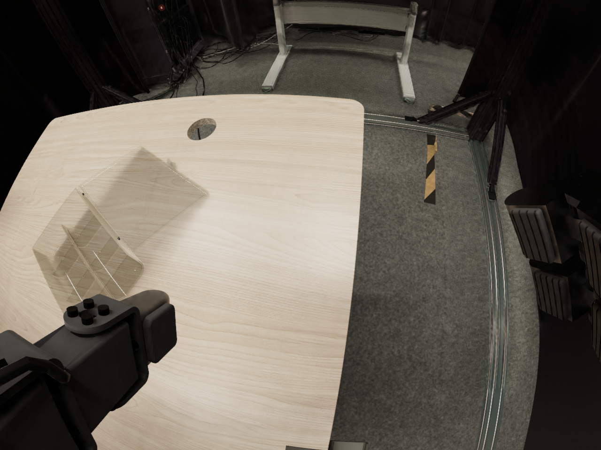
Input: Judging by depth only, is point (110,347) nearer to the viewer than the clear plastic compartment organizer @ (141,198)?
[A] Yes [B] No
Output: [A]
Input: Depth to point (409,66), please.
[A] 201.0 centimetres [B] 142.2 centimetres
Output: [B]
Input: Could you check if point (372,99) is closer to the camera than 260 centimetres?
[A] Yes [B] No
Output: [A]
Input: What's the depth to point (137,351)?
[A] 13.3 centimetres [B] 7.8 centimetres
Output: [B]
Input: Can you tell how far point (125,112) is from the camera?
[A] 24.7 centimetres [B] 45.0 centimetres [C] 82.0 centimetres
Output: [B]
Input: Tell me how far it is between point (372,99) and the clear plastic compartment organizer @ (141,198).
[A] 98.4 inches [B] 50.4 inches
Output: [B]
